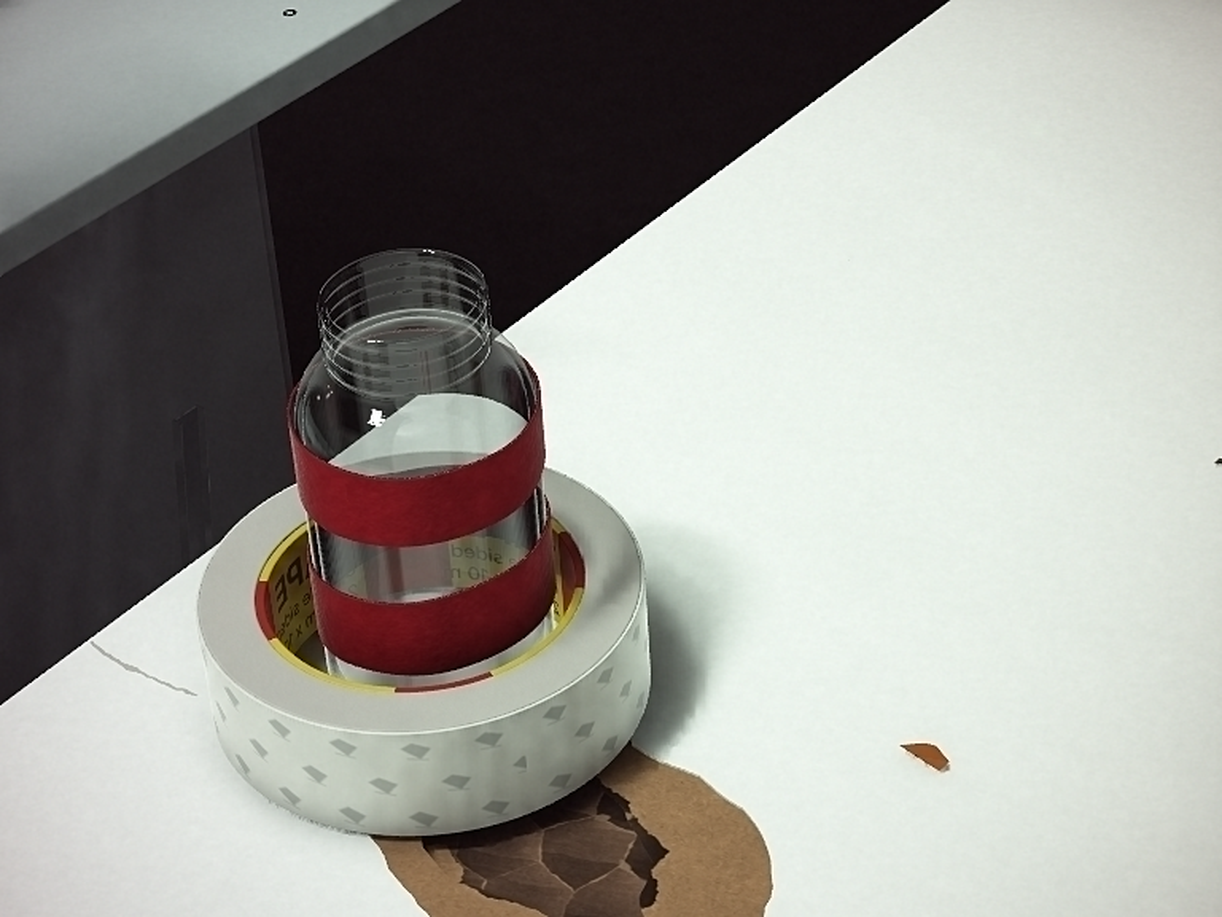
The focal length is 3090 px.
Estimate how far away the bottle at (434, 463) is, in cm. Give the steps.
Actual size ≈ 6.1 cm
Edges: (297, 483), (545, 448)
Size in the image = √((545 − 297)² + (483 − 448)²) = 250 px
Depth = focal length × actual size ÷ size in the image = 3090 × 6.1 ÷ 250 = 75.4 cm
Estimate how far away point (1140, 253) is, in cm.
95.4
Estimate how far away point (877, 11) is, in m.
2.639
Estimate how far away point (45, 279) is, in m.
1.229
